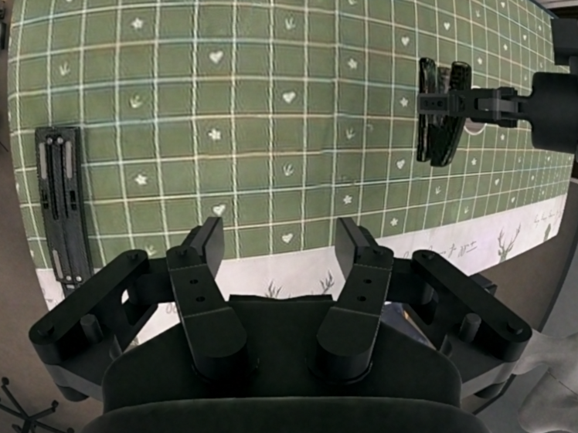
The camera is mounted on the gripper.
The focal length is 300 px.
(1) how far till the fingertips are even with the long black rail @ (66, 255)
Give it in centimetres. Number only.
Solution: 15.9
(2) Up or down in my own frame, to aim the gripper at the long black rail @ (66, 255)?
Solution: down
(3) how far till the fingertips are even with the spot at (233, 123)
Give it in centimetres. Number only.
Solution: 23.6
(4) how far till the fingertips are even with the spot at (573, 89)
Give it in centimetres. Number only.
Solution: 2.6
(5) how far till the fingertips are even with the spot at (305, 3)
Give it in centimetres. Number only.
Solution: 25.8
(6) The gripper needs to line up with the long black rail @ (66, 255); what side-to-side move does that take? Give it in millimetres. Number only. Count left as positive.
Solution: 293
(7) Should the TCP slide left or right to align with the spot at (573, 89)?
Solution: right
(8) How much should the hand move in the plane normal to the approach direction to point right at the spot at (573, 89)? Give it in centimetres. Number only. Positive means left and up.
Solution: [-24.3, 9.8]
